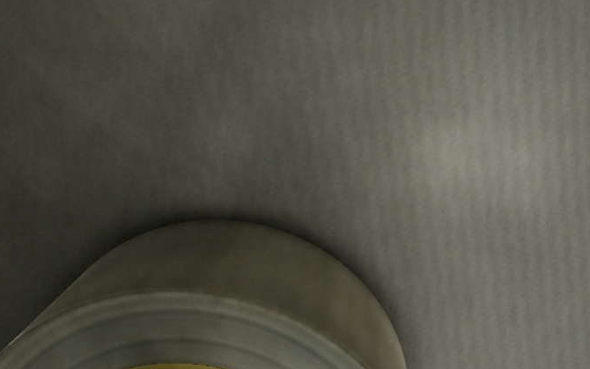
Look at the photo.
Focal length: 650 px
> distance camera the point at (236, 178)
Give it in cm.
18.1 centimeters
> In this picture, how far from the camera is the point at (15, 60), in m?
0.177 meters
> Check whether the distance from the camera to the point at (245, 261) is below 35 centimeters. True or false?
true
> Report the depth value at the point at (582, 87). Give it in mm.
170 millimeters
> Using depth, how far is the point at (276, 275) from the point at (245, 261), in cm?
0.8 centimeters
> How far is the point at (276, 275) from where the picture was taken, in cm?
15.0 centimeters
